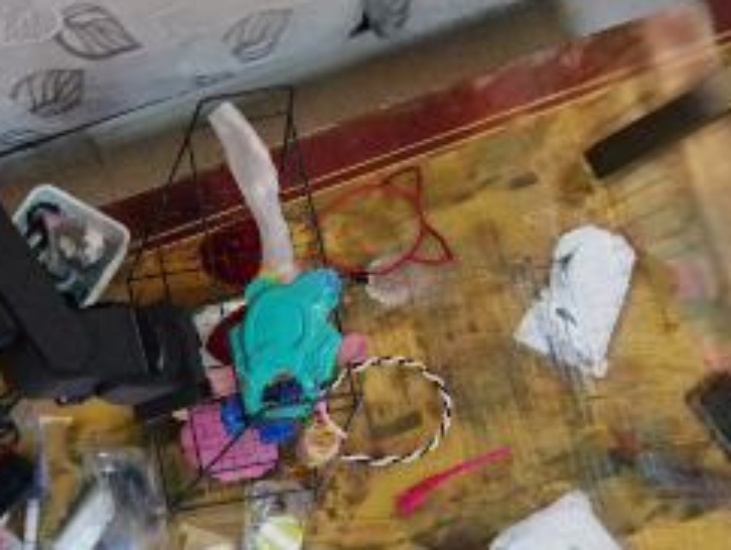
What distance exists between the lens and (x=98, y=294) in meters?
1.353

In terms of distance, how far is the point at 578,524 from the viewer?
1309 millimetres

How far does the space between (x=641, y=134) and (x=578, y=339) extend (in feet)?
0.986

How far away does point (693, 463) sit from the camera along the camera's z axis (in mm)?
1361

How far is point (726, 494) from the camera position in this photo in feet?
4.456

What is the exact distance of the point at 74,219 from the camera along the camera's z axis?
1.328m

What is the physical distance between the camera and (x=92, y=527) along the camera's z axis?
1.218 metres

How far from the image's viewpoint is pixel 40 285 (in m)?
0.850

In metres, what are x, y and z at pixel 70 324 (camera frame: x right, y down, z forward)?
(-0.230, 0.038, 0.854)

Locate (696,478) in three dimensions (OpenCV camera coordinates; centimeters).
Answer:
(38.5, 24.1, 135.4)

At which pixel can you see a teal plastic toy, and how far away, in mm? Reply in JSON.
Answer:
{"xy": [279, 318], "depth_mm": 942}

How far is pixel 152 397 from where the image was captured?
0.952 m
